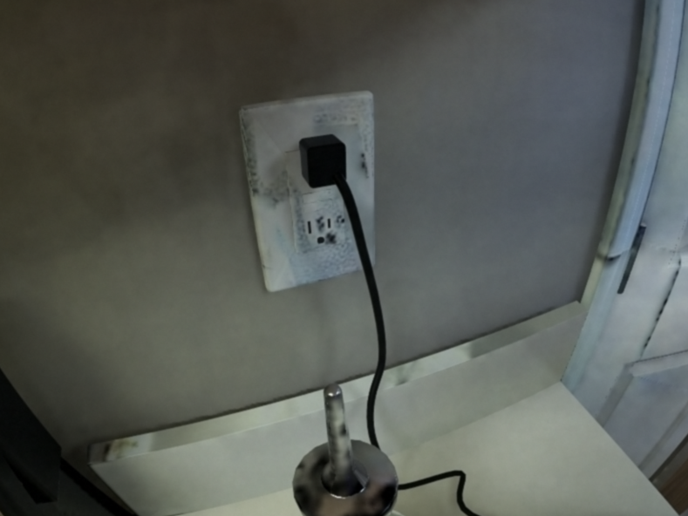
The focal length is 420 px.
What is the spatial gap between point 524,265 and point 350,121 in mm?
223

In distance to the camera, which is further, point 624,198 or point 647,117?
point 624,198

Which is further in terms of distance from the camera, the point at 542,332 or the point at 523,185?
the point at 542,332

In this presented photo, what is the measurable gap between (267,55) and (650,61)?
0.32m

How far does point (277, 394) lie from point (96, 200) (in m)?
0.21

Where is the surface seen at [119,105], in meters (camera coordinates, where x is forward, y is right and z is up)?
(0.192, -0.119, 0.079)

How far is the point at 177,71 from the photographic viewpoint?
7.63 inches

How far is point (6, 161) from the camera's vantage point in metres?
0.18

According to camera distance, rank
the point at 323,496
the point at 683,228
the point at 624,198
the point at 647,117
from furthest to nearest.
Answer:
the point at 683,228
the point at 624,198
the point at 647,117
the point at 323,496

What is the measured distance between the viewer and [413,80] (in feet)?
0.78

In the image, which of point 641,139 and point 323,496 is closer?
point 323,496

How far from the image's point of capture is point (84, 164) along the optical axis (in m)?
0.20

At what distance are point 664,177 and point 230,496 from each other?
548 mm

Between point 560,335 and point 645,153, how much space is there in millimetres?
200

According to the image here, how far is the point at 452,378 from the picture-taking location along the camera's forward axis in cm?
34.9

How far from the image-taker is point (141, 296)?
252mm

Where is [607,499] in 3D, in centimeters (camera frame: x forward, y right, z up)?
(30.7, 25.1, -23.6)

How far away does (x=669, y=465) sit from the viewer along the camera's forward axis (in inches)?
31.57

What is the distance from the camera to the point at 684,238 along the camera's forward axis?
415 millimetres

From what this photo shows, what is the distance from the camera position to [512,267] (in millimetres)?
357

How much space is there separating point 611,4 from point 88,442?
22.32 inches

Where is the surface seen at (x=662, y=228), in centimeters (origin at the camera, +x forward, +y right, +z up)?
(39.6, 37.1, 3.5)

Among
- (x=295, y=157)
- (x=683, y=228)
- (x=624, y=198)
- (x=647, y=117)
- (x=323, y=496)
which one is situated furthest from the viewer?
(x=683, y=228)
